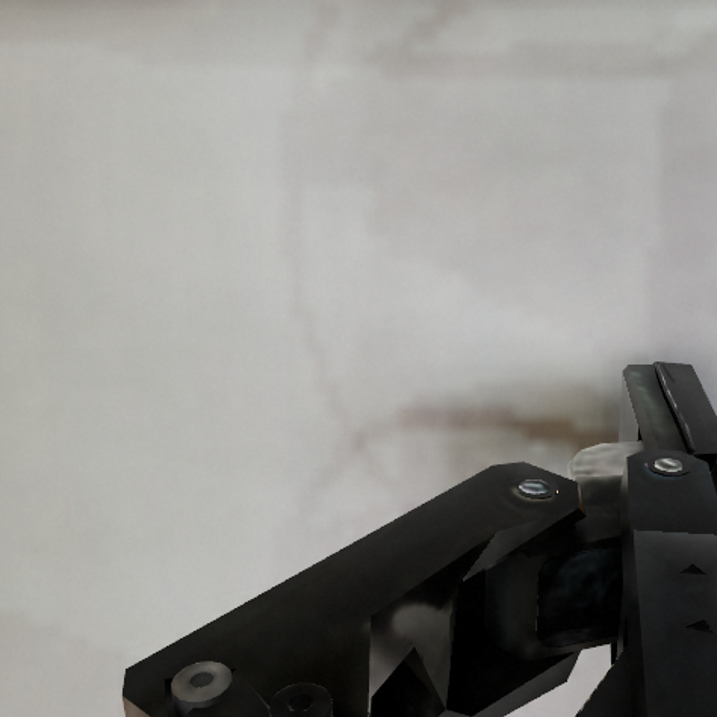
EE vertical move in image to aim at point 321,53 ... Up
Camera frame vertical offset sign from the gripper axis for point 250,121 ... Up
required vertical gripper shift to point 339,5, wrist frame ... Up 3 inches
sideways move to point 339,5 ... Left 2 inches
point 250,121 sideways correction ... Left 3 inches
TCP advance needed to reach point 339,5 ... 2 inches
